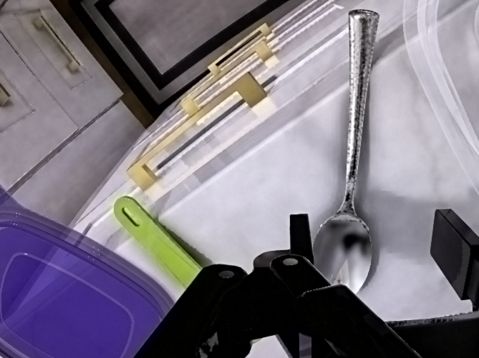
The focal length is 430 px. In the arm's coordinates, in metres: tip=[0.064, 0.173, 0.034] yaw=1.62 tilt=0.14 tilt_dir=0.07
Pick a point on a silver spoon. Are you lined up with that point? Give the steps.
Silver spoon: pixel (345, 236)
Where the gripper would land: (353, 183)
Offset right in the picture ≈ 0.000 m
Offset up in the picture ≈ -0.040 m
Picture right, in the arm's axes = (cos(yaw), sin(yaw)) = (cos(1.62), sin(1.62)) = (-0.049, 0.999)
Picture up, in the arm's axes = (-sin(yaw), cos(yaw)) = (-0.999, -0.049)
Move = offset right × picture right + offset up × picture up = 0.000 × (-0.049, 0.999) + (-0.040) × (-0.999, -0.049) = (0.040, 0.002) m
Target = tip + move = (0.064, 0.173) + (0.040, 0.002) = (0.104, 0.175) m
Distance to move = √(0.040² + 0.002²) = 0.040 m
Lined up (within 0.02 m)? 0.040 ≥ 0.02, so no
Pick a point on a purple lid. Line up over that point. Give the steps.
Purple lid: pixel (44, 284)
Where the gripper would land: (353, 183)
Offset right in the picture ≈ -0.200 m
Offset up in the picture ≈ -0.080 m
Picture right, in the arm's axes = (cos(yaw), sin(yaw)) = (cos(1.62), sin(1.62)) = (-0.049, 0.999)
Picture up, in the arm's axes = (-sin(yaw), cos(yaw)) = (-0.999, -0.049)
Move = offset right × picture right + offset up × picture up = -0.200 × (-0.049, 0.999) + (-0.080) × (-0.999, -0.049) = (0.090, -0.196) m
Target = tip + move = (0.064, 0.173) + (0.090, -0.196) = (0.154, -0.023) m
Distance to move = √(0.090² + (-0.196)²) = 0.216 m
Already lined up (within 0.02 m)? 0.216 ≥ 0.02, so no
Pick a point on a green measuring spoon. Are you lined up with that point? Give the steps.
Green measuring spoon: pixel (171, 264)
Where the gripper would land: (353, 183)
Offset right in the picture ≈ -0.101 m
Offset up in the picture ≈ -0.053 m
Picture right, in the arm's axes = (cos(yaw), sin(yaw)) = (cos(1.62), sin(1.62)) = (-0.049, 0.999)
Picture up, in the arm's axes = (-sin(yaw), cos(yaw)) = (-0.999, -0.049)
Move = offset right × picture right + offset up × picture up = -0.101 × (-0.049, 0.999) + (-0.053) × (-0.999, -0.049) = (0.058, -0.098) m
Target = tip + move = (0.064, 0.173) + (0.058, -0.098) = (0.122, 0.075) m
Distance to move = √(0.058² + (-0.098)²) = 0.114 m
Lined up (within 0.02 m)? 0.114 ≥ 0.02, so no
